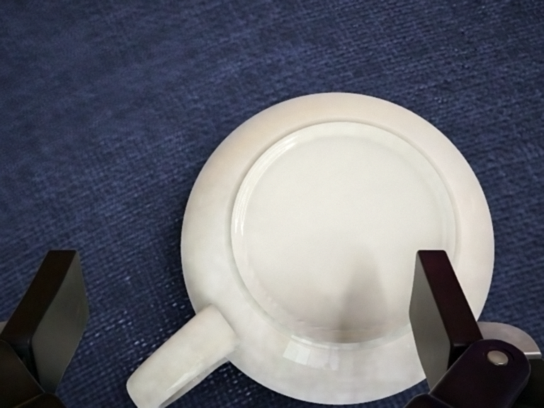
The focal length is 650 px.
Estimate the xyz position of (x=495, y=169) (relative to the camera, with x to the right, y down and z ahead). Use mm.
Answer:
(104, -16, 305)

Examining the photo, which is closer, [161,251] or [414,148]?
[414,148]

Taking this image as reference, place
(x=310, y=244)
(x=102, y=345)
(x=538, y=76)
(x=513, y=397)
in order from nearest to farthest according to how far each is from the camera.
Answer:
(x=513, y=397) → (x=310, y=244) → (x=102, y=345) → (x=538, y=76)

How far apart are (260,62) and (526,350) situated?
21.6cm

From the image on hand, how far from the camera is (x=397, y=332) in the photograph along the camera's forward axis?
0.673 feet

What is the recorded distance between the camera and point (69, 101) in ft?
1.039

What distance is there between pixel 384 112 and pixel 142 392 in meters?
0.128

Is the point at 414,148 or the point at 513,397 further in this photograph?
the point at 414,148

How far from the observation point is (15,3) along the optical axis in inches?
12.91

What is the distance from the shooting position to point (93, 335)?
29.4 cm

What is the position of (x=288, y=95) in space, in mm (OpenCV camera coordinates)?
(8, -52, 315)

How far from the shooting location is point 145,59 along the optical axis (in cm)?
32.0

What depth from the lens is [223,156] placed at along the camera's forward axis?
0.752ft

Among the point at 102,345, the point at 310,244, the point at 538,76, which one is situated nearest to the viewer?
the point at 310,244

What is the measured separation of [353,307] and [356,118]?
0.206 ft

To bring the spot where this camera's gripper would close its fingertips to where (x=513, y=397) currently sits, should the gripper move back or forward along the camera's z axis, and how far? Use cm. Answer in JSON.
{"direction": "back", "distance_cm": 6.4}

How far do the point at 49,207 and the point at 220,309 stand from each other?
0.424 ft

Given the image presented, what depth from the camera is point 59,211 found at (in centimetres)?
30.6

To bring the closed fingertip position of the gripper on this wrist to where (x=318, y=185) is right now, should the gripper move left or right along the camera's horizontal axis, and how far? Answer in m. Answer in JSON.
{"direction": "right", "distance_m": 0.022}

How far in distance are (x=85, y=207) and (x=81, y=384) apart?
8.0cm

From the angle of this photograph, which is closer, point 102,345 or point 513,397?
point 513,397

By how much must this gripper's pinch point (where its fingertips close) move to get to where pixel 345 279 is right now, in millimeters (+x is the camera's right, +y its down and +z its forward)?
(30, 10, 27)

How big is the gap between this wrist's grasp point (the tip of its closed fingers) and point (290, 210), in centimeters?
3.6

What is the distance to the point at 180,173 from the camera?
308 millimetres

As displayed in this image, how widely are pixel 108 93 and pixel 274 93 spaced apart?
81mm

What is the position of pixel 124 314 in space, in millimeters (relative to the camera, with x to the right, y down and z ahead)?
(-67, 50, 296)

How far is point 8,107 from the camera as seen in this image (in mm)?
317
